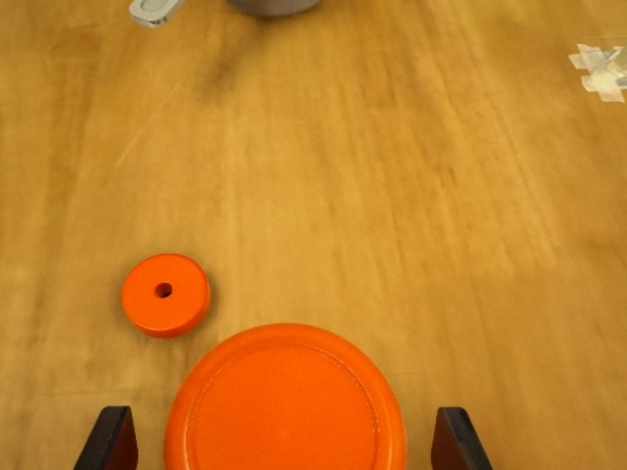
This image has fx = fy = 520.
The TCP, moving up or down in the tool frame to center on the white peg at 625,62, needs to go 8.0 centimetres up.
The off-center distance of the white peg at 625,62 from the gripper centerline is 19.2 centimetres right.
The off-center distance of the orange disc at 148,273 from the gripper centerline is 6.0 centimetres left.
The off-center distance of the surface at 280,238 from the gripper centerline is 0.3 centimetres left.
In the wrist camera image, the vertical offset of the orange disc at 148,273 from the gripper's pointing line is 0.4 centimetres up.
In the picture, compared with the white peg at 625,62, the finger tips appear lower.
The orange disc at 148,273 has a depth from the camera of 22.3 centimetres.
